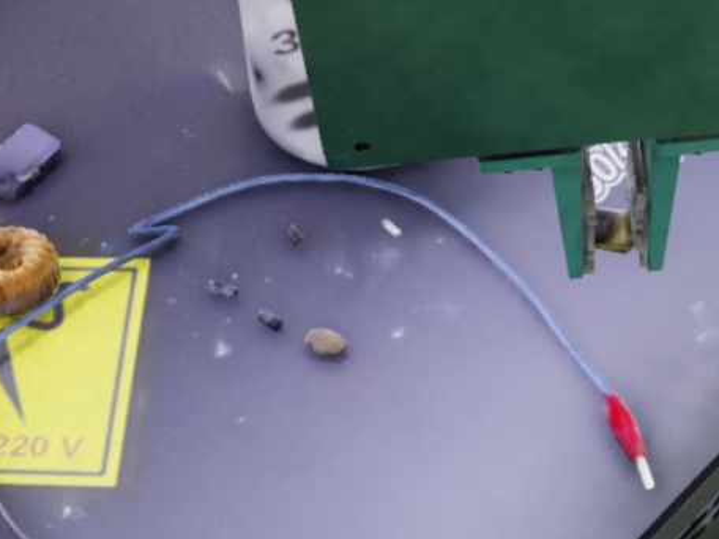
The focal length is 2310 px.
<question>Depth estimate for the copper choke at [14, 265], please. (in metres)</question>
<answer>0.775</answer>
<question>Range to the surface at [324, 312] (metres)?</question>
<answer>0.764</answer>
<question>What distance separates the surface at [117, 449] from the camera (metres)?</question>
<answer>0.731</answer>
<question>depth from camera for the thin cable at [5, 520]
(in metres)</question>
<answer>0.706</answer>
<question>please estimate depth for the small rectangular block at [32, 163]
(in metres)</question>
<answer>0.809</answer>
